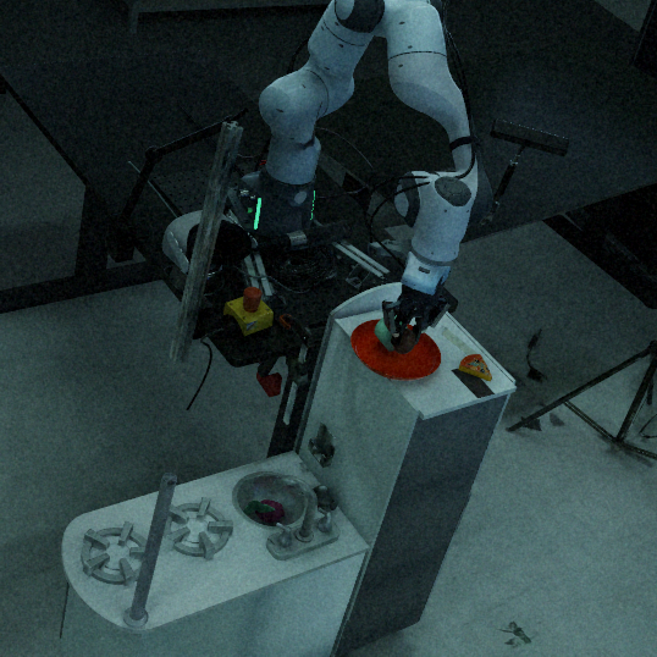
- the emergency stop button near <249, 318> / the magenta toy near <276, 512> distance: 0.4m
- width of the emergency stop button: 0.1m
